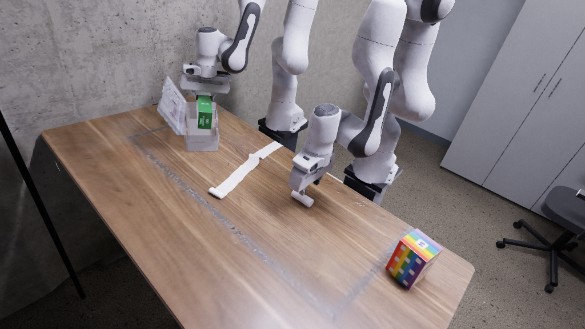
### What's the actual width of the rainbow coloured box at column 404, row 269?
14.9 cm

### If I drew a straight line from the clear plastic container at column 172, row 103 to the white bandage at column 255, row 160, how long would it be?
42.5 cm

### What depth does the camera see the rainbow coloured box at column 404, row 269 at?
81.5 cm

